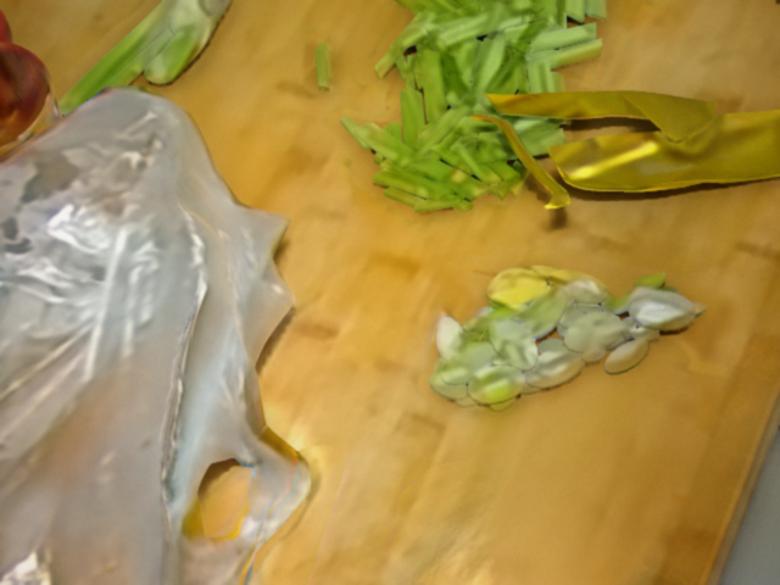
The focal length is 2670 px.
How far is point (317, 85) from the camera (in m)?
1.295
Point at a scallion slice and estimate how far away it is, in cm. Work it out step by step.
Position in the image: (633, 357)
Edge pixels: (604, 370), (649, 343)
Size in pixels = sqrt((649 - 604)^2 + (370 - 343)^2) = 52 px
Physical size: about 2.3 cm
Depth = focal length * physical size / size in pixels = 2670 * 2.3 / 52 = 118.1 cm
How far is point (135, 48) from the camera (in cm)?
131.7
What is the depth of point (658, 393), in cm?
115.2
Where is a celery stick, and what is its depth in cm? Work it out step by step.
Position in the image: (444, 131)
Edge pixels: (419, 149), (478, 94)
Size in pixels = sqrt((478 - 419)^2 + (149 - 94)^2) = 81 px
Physical size: about 3.9 cm
Depth = focal length * physical size / size in pixels = 2670 * 3.9 / 81 = 128.6 cm
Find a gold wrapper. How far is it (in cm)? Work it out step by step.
Position in the image: (646, 155)
Edge pixels: (631, 90), (631, 191)
Size in pixels = 191 - 90 = 101 px
Physical size: about 4.8 cm
Depth = focal length * physical size / size in pixels = 2670 * 4.8 / 101 = 126.9 cm
